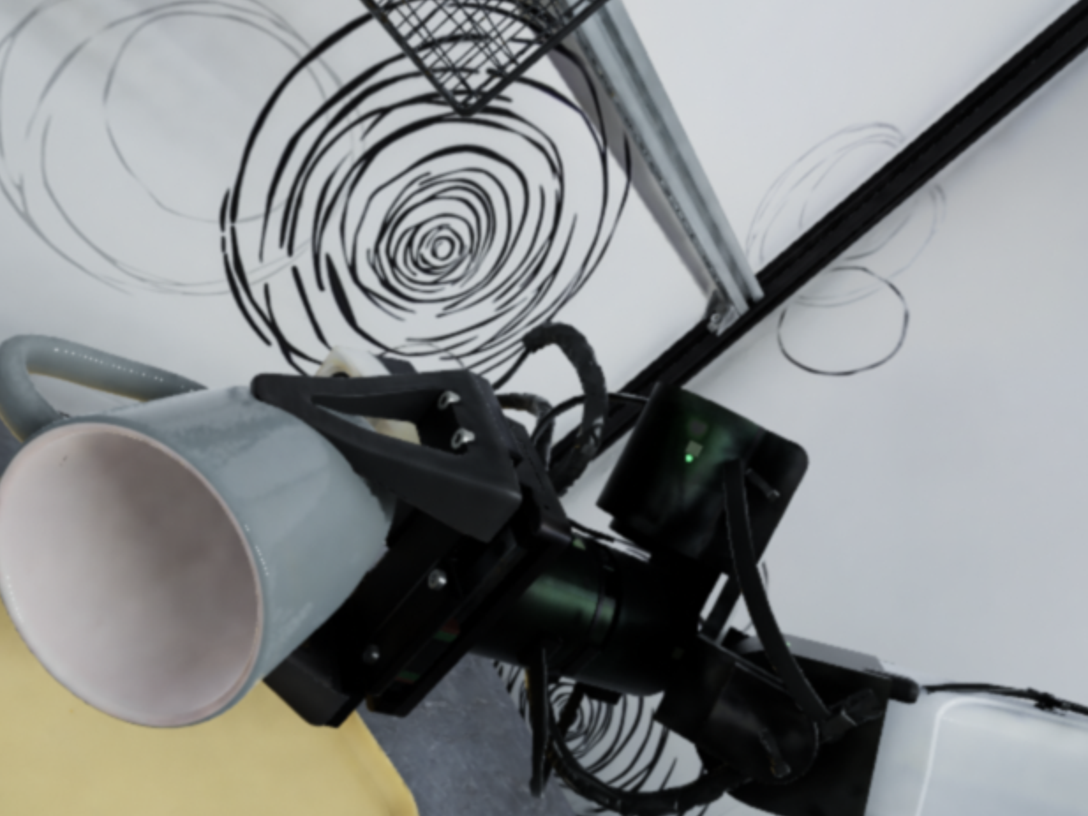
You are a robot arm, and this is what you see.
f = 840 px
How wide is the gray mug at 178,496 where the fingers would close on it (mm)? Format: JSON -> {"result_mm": 83}
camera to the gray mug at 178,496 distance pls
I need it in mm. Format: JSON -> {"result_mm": 271}
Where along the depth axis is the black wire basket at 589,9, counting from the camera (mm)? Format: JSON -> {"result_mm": 325}
